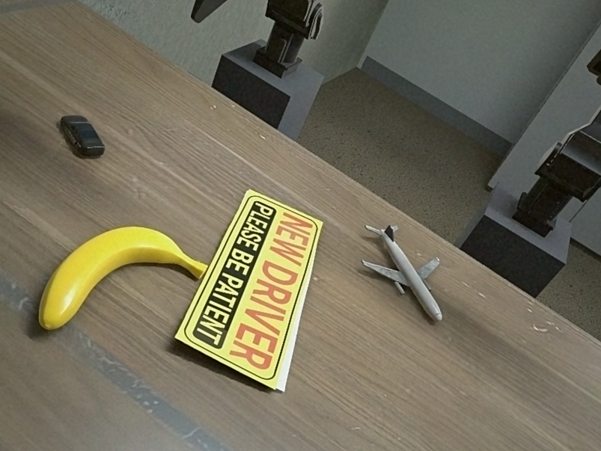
> Is the yellow toy banana at (64, 290) more remote from the camera than the black toy car at (82, 137)?
no
> In this picture, how far from the camera is the white toy airplane at (401, 263)? Give it in millimeters.
730 mm from the camera.
> Could you work out the distance between the white toy airplane at (401, 263) and the surface at (165, 396)? Give it in millimeters.
The distance is about 339 mm.
> Quick one: depth of the surface at (102, 51)? Give it in millimeters.
Roughly 872 mm.
> Given the surface at (530, 216) and the surface at (278, 446), return the one farther from the camera.
the surface at (530, 216)
